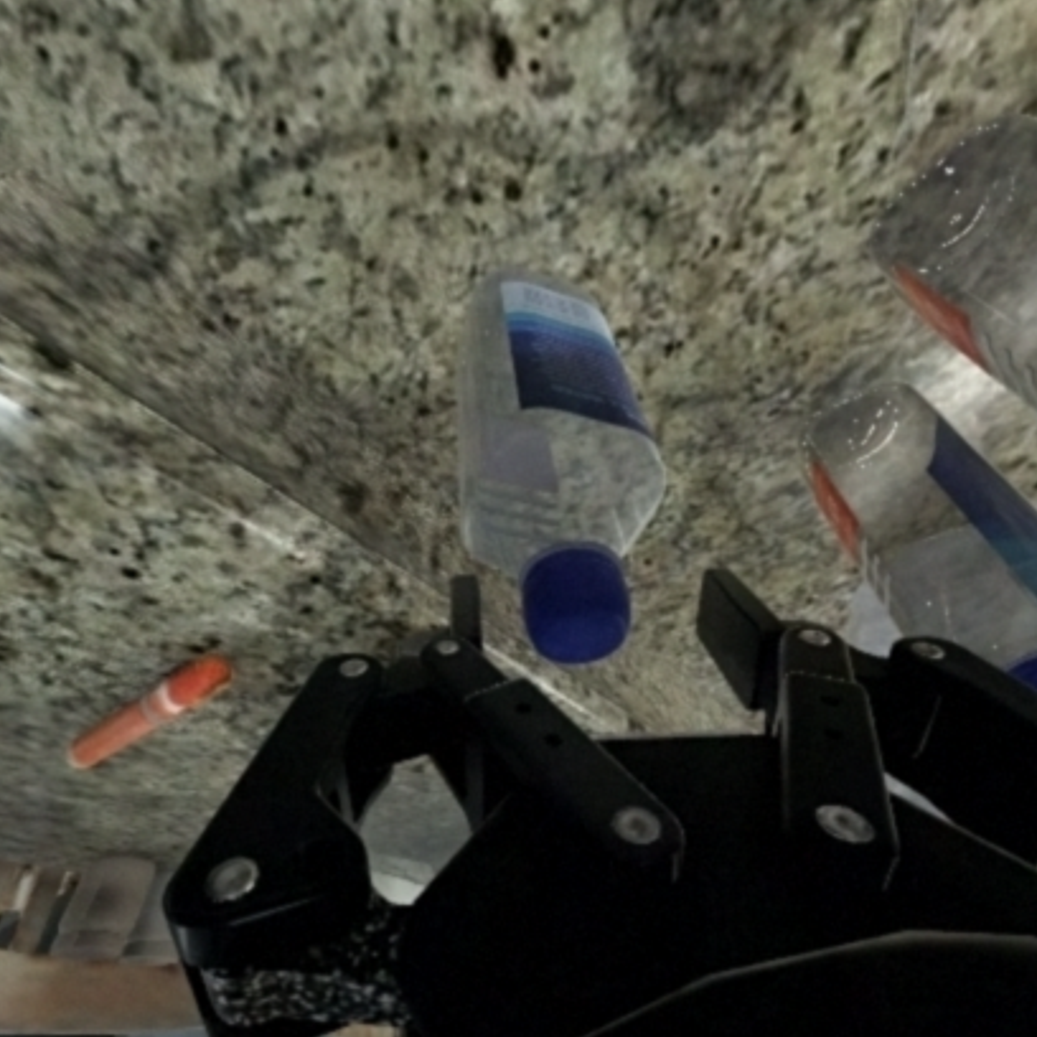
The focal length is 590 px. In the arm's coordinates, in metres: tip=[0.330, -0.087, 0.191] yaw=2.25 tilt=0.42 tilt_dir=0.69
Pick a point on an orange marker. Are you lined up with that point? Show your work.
Orange marker: at (82, 753)
Going straight down, the gripper lands at: (532, 338)
Offset right in the picture ≈ -0.239 m
Offset up in the picture ≈ -0.154 m
Picture right, in the arm's axes = (cos(yaw), sin(yaw)) = (cos(2.25), sin(2.25)) = (-0.628, 0.778)
Picture up, in the arm's axes = (-sin(yaw), cos(yaw)) = (-0.778, -0.628)
Move = offset right × picture right + offset up × picture up = -0.239 × (-0.628, 0.778) + (-0.154) × (-0.778, -0.628) = (0.270, -0.089) m
New position = tip + move = (0.330, -0.087) + (0.270, -0.089) = (0.600, -0.176) m
Length of the move = √(0.270² + (-0.089)²) = 0.284 m
Lined up (within 0.02 m)? 0.284 ≥ 0.02, so no
